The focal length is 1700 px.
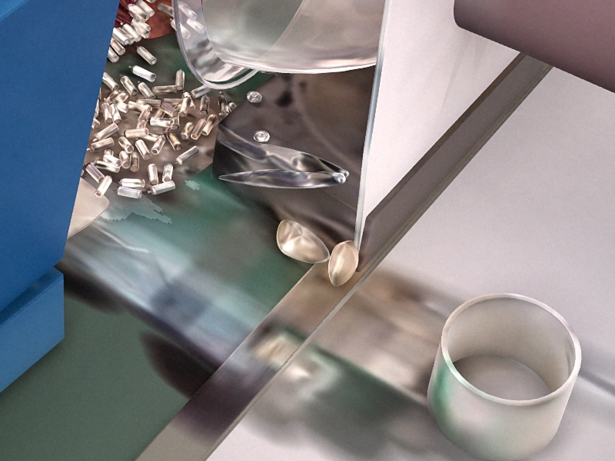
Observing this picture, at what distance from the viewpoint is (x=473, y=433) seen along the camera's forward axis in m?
0.87

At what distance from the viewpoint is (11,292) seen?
0.83 m

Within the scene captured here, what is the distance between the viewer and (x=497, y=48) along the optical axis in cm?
98.1

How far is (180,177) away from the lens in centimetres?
99.1

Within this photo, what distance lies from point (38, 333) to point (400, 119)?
218 mm

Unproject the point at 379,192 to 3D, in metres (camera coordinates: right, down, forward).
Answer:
(0.039, -0.021, 0.923)

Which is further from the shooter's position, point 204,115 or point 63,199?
point 204,115

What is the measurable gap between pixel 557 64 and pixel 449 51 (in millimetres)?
62

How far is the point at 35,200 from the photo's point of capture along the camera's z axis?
780 millimetres

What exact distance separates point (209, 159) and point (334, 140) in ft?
0.28

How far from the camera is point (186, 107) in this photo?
1.01 metres

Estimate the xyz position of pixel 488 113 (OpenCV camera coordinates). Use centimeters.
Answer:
(10.8, -7.0, 101.9)

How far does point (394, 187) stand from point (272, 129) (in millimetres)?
79

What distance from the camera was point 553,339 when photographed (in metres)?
0.90

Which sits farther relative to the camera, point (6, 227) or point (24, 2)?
point (6, 227)

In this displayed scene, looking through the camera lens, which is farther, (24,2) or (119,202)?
(119,202)

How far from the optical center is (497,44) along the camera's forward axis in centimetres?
97.7
